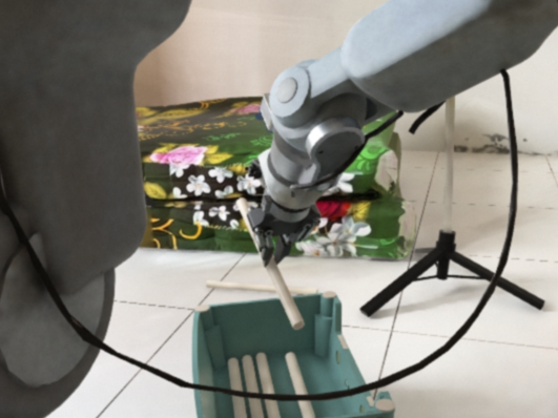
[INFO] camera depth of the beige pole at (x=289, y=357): 3ft
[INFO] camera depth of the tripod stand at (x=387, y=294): 4ft
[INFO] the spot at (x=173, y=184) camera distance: 5ft
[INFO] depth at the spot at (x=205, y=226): 5ft
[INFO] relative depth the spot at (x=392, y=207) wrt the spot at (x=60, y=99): 4ft
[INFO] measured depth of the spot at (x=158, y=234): 5ft
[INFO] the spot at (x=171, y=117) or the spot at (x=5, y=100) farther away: The spot at (x=171, y=117)
